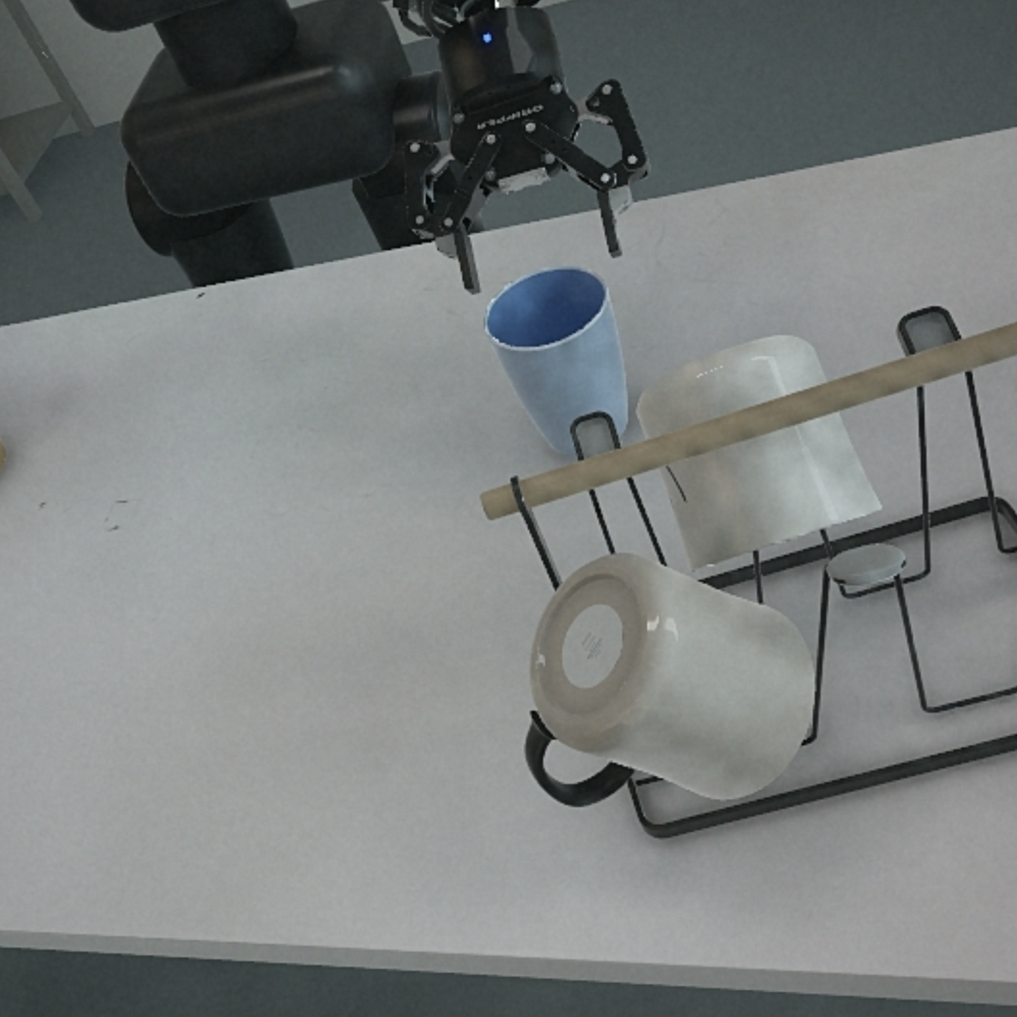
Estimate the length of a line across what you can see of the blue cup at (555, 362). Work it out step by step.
Actual size ≈ 7.1 cm
Edge pixels: (510, 382), (618, 335)
Size in pixels = sqrt((618 - 510)^2 + (382 - 335)^2) = 118 px
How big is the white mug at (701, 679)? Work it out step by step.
Actual size ≈ 12.1 cm
Edge pixels: (529, 679), (814, 679)
Size in pixels = 814 - 529 = 285 px
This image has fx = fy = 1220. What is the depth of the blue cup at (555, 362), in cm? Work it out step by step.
Depth = focal length * actual size / size in pixels = 1220 * 7.1 / 118 = 73.4 cm
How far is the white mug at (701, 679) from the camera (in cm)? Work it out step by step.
Depth = focal length * actual size / size in pixels = 1220 * 12.1 / 285 = 51.8 cm
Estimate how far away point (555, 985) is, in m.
1.29
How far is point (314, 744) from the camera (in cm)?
71.1
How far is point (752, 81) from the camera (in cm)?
234.9
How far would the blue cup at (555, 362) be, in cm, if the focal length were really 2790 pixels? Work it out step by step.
Depth = focal length * actual size / size in pixels = 2790 * 7.1 / 118 = 167.9 cm
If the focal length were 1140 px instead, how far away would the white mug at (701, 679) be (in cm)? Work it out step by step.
Depth = focal length * actual size / size in pixels = 1140 * 12.1 / 285 = 48.4 cm
